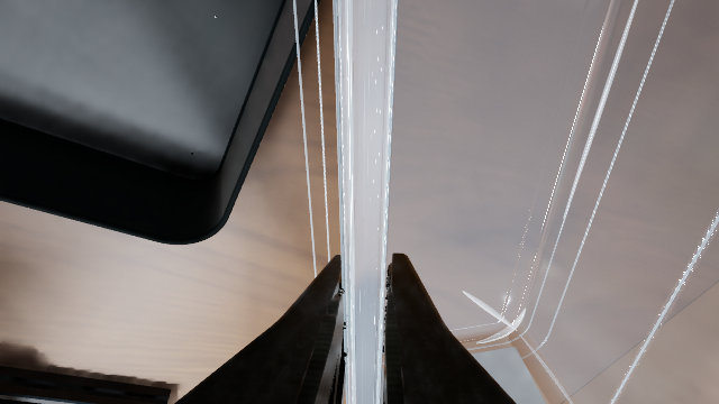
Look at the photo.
(1) How much distance separates the camera from the spot at (114, 265)?
Solution: 25.7cm, roughly.
(2) the depth at the spot at (310, 279)?
Solution: Maybe 28.2cm.
(3) I'd like the distance from the camera to the spot at (303, 82).
Solution: About 20.5cm from the camera.
(4) Quick one: depth of the spot at (5, 257)?
Solution: The depth is 24.5cm.
(5) Please compute the straight-line distance between the spot at (5, 257) and the spot at (114, 265).
Solution: Best guess: 5.7cm.
(6) Now determine: the spot at (154, 187) or the spot at (276, 255), which is farther from the camera?
Solution: That's the spot at (276, 255).
